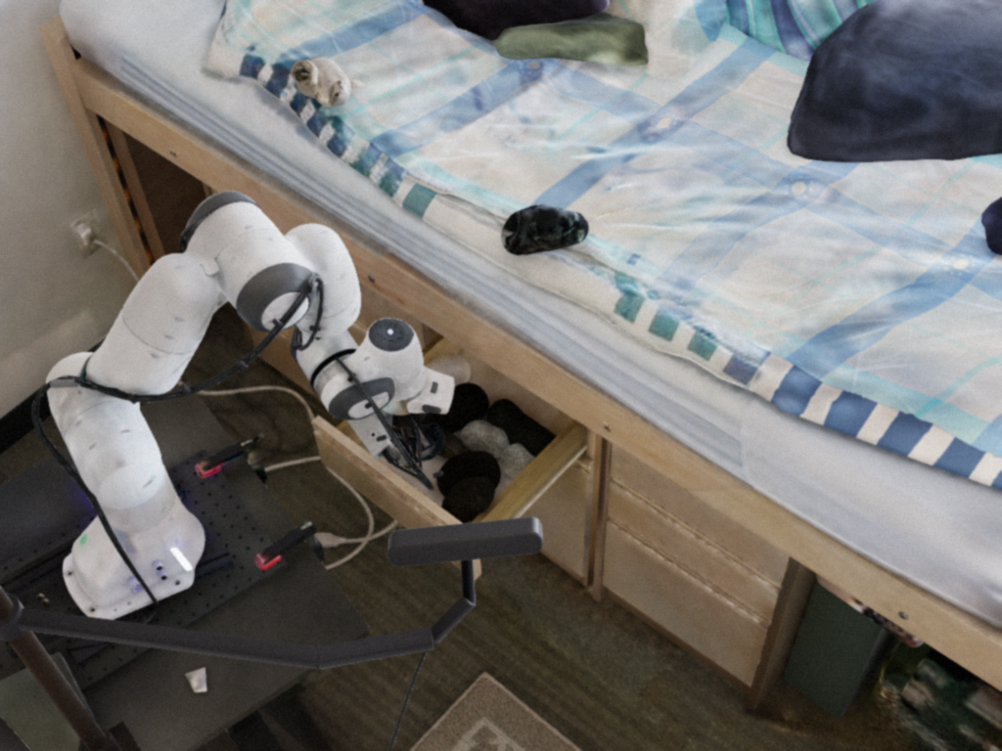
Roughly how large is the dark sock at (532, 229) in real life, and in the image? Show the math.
Physical size ≈ 13.5 cm
Endpoints: (501, 235), (586, 221)
Apparent size = √((586 − 501)² + (235 − 221)²) = 86 px
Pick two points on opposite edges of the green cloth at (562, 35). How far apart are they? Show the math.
Physical size ≈ 24.4 cm
Endpoints: (502, 33), (644, 40)
Apparent size = √((644 − 502)² + (40 − 33)²) = 142 px
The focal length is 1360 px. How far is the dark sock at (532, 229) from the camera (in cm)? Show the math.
Depth = focal length × physical size / apparent size = 1360 × 13.5 / 86 = 213.5 cm
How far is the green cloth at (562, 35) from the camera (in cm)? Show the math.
Depth = focal length × physical size / apparent size = 1360 × 24.4 / 142 = 233.7 cm
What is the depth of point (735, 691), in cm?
280.7
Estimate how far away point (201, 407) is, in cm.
237.0
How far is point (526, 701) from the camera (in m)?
2.807
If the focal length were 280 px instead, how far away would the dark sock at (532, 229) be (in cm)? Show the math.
Depth = focal length × physical size / apparent size = 280 × 13.5 / 86 = 44.0 cm
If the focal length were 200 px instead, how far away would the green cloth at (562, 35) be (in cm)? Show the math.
Depth = focal length × physical size / apparent size = 200 × 24.4 / 142 = 34.4 cm
